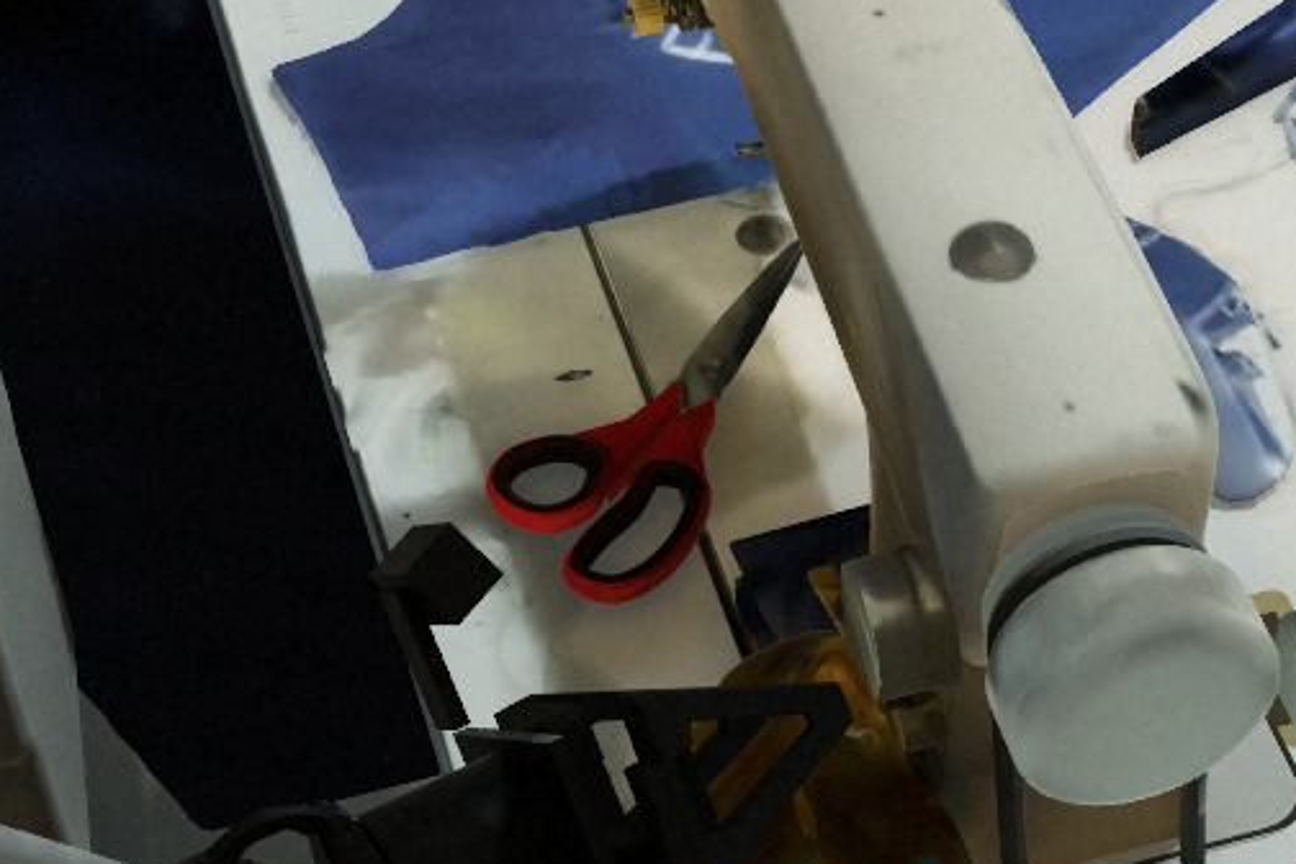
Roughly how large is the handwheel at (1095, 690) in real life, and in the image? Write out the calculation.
Real span ≈ 9.0 cm
Edges: (1002, 737), (1257, 610)
Span in the image = √((1257 - 1002)² + (737 - 610)²) = 285 px
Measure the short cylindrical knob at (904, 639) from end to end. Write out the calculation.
Real span ≈ 4.8 cm
Edges: (883, 552), (917, 691)
Span in the image = √((917 - 883)² + (691 - 552)²) = 143 px
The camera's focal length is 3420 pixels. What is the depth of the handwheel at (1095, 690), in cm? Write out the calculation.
Depth = focal length · real span / span in the image = 3420 · 9.0 / 285 = 108.0 cm
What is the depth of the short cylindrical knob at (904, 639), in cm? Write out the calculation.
Depth = focal length · real span / span in the image = 3420 · 4.8 / 143 = 114.8 cm
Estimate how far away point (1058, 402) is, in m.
1.11
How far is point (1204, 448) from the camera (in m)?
1.12
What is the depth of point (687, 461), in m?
1.38
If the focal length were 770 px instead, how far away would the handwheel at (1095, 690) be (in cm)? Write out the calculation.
Depth = focal length · real span / span in the image = 770 · 9.0 / 285 = 24.3 cm
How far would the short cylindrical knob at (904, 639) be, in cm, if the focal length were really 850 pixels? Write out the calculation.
Depth = focal length · real span / span in the image = 850 · 4.8 / 143 = 28.5 cm
